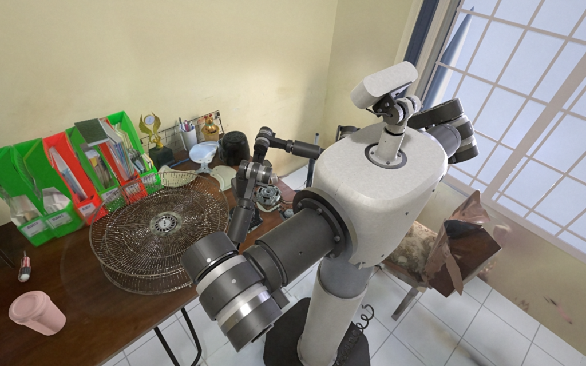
I'd like the distance from the camera to the books located at (118,149).
Answer: 1.156 metres
Which of the two, the white book located at (68,178) or the point at (398,317), is further from the camera?
Answer: the point at (398,317)
Camera-to-point at (52,214) range?
Answer: 1.089 metres
Could you check if the pink tumbler located at (22,310) is closer to the camera than 2 metres?
Answer: yes
How far is the dark green notepad located at (94,128) from where the picture was taken?
Answer: 1.175 metres
Q: distance between the metal fan guard located at (155,232) and the point at (435,233)?
Answer: 1.398 metres
Which one is more distant from the lens: the point at (435,233) or the point at (26,154)?
Answer: the point at (435,233)
